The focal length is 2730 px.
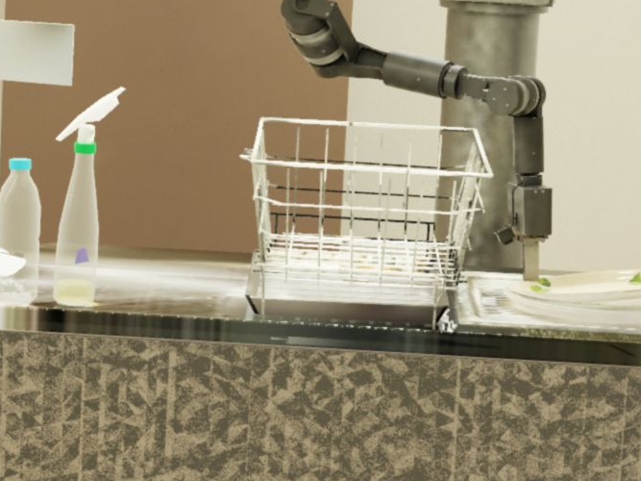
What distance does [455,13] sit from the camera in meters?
4.612

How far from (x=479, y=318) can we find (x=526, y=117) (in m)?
0.375

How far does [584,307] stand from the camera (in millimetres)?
4094

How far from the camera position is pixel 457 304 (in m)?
4.182

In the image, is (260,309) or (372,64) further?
(372,64)

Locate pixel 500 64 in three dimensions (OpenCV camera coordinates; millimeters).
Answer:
(303, -295, 4589)

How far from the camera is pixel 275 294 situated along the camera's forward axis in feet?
13.619

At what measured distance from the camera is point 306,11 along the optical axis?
4.278 m

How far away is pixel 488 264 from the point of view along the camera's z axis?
4.645m

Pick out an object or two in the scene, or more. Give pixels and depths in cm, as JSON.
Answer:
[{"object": "wire dish rack", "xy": [470, 186], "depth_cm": 422.3}, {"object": "white plate", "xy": [582, 291], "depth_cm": 423.3}, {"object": "rectangular wall panel", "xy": [16, 51], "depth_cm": 392.1}, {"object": "clear bottle", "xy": [11, 242], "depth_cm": 397.4}, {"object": "spray bottle", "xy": [76, 244], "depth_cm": 398.8}]

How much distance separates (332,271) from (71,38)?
2.262 feet

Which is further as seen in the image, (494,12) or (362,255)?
(494,12)

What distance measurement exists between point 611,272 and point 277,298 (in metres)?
0.641

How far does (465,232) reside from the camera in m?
4.096

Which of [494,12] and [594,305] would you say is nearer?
[594,305]

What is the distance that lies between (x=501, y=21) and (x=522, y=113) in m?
0.386

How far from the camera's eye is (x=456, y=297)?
4241 millimetres

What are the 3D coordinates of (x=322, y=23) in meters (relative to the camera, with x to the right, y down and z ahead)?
(0.003, -0.341, 4.288)
